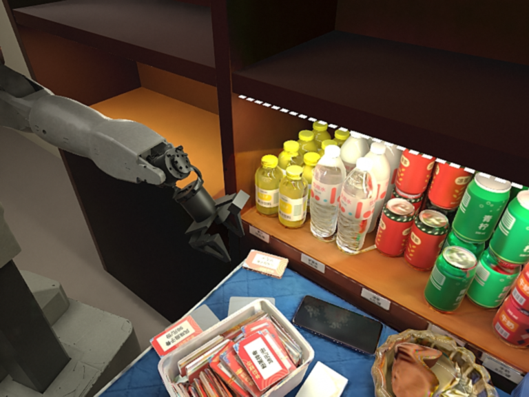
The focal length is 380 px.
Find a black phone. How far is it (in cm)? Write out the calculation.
Location: (341, 320)
Edge pixels: (298, 309), (379, 341)
Apparent size = sqrt((379 - 298)**2 + (341 - 309)**2) = 87 px
Real size ~ 16.4 cm
Distance = focal length * real size / apparent size = 380 * 16.4 / 87 = 71.6 cm
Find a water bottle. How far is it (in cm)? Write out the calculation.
Location: (355, 202)
Edge pixels: (338, 206), (373, 213)
Apparent size = sqrt((373 - 338)**2 + (213 - 206)**2) = 36 px
Real size ~ 7.0 cm
Distance = focal length * real size / apparent size = 380 * 7.0 / 36 = 73.9 cm
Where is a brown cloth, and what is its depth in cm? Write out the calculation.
Location: (410, 380)
Edge pixels: (392, 368), (433, 372)
Apparent size = sqrt((433 - 392)**2 + (372 - 368)**2) = 41 px
Real size ~ 6.8 cm
Distance = focal length * real size / apparent size = 380 * 6.8 / 41 = 63.0 cm
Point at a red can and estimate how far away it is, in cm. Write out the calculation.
Location: (426, 253)
Edge pixels: (414, 267), (437, 211)
Apparent size = sqrt((437 - 414)**2 + (267 - 211)**2) = 61 px
Real size ~ 12.6 cm
Distance = focal length * real size / apparent size = 380 * 12.6 / 61 = 78.5 cm
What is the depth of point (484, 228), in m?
0.664
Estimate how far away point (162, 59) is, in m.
0.821
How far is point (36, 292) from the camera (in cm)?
126.3
